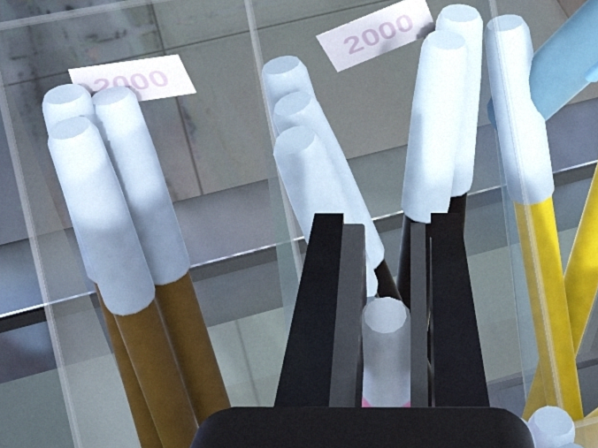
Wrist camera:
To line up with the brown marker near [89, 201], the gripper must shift left.
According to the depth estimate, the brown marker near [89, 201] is 0.21 meters from the camera.
